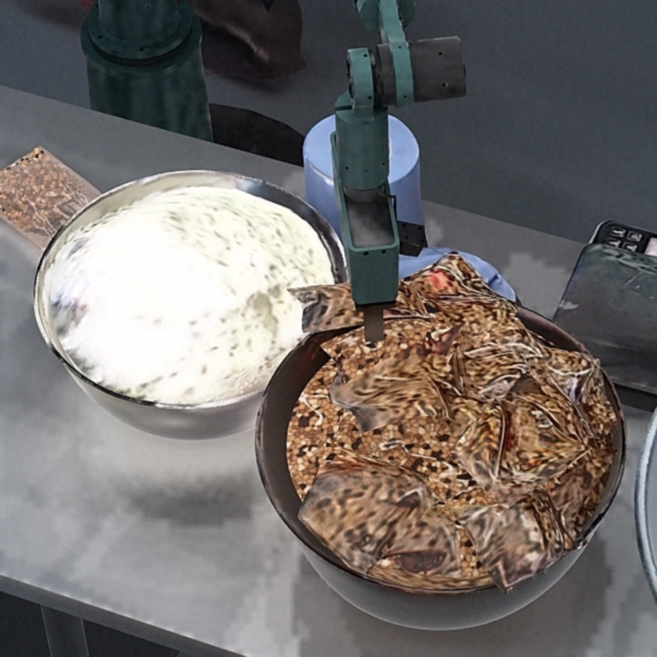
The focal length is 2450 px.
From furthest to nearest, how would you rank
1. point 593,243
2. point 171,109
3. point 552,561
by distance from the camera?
1. point 171,109
2. point 593,243
3. point 552,561

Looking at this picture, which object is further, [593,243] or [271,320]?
[593,243]

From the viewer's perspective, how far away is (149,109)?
126.39 inches

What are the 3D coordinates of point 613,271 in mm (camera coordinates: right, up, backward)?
(302, 60, -2595)

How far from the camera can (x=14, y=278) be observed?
105.44 inches

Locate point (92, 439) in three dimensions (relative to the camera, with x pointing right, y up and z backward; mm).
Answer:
(-243, -114, -2527)

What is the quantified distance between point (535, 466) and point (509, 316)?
181 mm

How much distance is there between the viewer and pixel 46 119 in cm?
284.1

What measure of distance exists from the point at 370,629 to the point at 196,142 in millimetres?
699

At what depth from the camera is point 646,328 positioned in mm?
2541

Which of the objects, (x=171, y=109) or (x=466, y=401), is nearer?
(x=466, y=401)

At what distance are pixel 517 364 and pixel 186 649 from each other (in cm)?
43.1

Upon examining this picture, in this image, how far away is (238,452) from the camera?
8.235 ft

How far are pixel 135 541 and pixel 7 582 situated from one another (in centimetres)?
13.2

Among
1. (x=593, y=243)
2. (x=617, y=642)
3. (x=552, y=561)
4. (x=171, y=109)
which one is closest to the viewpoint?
(x=552, y=561)

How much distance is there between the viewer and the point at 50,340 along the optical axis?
8.012 ft

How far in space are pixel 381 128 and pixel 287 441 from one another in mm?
339

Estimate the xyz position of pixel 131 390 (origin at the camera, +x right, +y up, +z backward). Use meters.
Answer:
(-0.194, -0.061, -2.415)

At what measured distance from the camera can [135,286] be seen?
2.462 metres

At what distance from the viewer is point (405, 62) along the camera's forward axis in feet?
6.866

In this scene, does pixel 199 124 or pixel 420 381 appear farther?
pixel 199 124

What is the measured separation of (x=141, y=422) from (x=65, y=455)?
0.387ft

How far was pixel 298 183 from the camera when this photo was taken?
108.73 inches
